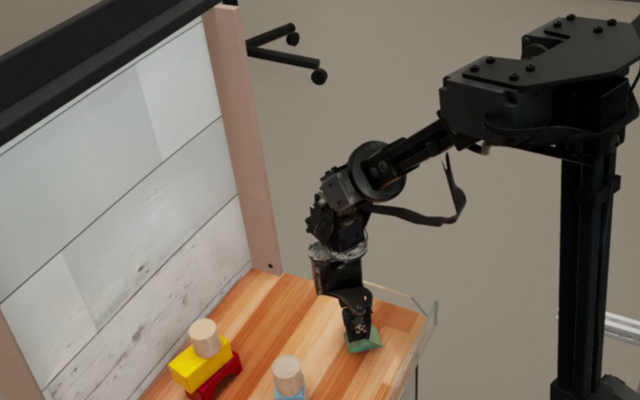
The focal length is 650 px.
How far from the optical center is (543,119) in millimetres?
321

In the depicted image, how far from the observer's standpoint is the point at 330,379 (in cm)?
69.5

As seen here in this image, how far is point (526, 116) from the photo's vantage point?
0.312m

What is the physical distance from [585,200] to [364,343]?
1.368 ft

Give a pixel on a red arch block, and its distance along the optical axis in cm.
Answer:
(203,391), 66.1 cm

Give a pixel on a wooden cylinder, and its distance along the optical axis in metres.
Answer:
(206, 330), 0.647 metres

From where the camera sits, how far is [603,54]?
31.4 centimetres

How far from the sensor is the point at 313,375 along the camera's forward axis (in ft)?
2.298

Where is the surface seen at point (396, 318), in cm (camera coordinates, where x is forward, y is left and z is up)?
(75.4, -8.9, -13.9)

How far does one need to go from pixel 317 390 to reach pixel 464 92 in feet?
1.475

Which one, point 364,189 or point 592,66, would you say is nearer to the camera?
point 592,66

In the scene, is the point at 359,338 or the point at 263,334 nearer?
the point at 359,338

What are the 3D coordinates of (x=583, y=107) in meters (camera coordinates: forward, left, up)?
(0.313, -0.126, 0.044)

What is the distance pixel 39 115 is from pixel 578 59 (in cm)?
36.3

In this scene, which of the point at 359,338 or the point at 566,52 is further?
the point at 359,338

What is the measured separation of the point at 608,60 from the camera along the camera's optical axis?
30.8 centimetres

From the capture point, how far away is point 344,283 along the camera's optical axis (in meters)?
0.638

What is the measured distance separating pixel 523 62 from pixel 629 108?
0.195 feet

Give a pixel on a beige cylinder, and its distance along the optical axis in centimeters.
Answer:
[285,384], 63.4 centimeters

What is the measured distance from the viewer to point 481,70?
0.324 m
